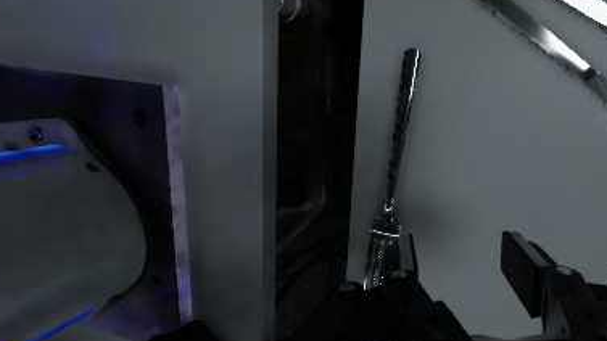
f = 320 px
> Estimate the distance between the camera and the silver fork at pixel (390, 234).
The distance between the lens and the silver fork at pixel (390, 234) is 10.4 inches.
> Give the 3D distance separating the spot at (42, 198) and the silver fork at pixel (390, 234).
Measured in 3D, the distance from the spot at (42, 198) to the silver fork at pixel (390, 234) is 9.8 inches.
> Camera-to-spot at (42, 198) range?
The image puts the spot at (42, 198) at a depth of 11.0 inches.
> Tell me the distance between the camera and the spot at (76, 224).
Measured from the camera, the spot at (76, 224) is 11.2 inches away.
